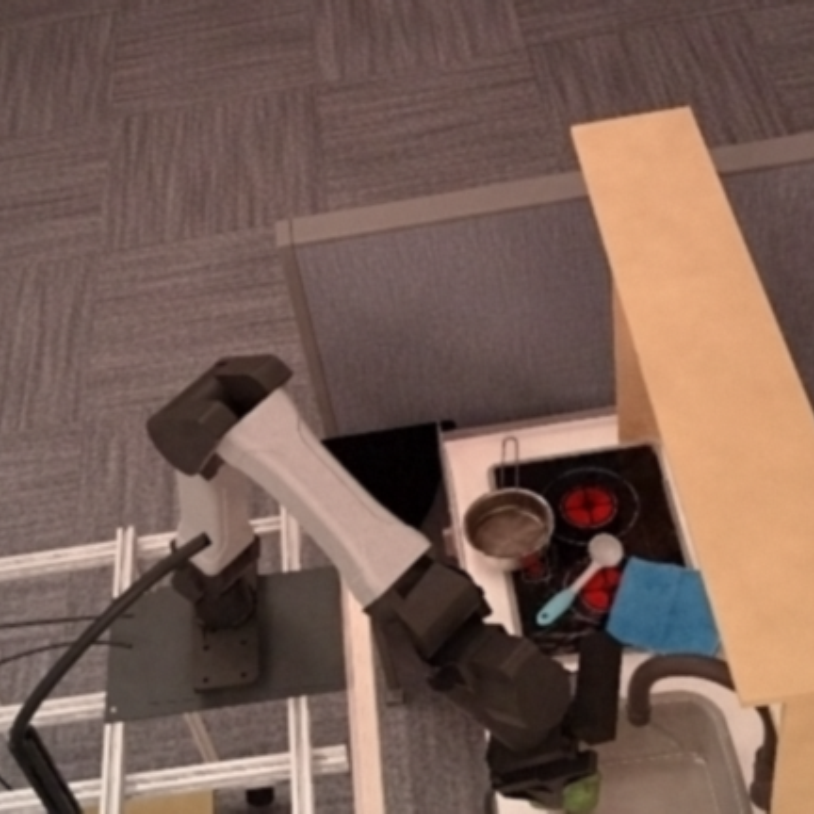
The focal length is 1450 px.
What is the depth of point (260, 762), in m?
1.473
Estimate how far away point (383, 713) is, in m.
2.212
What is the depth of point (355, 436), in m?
1.803
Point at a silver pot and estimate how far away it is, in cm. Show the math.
Position in the image: (524, 517)
Edges: (485, 493), (552, 529)
Span in pixels = √((552 − 485)² + (529 − 493)²) = 76 px
Actual span ≈ 8.3 cm
Depth = focal length × actual span ÷ span in pixels = 1450 × 8.3 ÷ 76 = 158.4 cm
